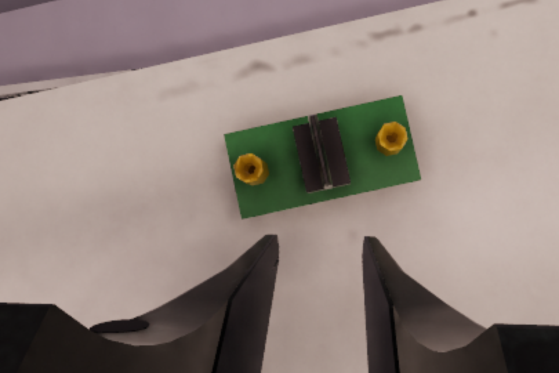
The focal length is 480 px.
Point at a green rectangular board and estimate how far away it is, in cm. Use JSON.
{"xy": [381, 131], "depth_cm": 20.2}
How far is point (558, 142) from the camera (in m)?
0.24
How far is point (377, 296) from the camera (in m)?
0.11
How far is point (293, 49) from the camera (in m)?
0.24
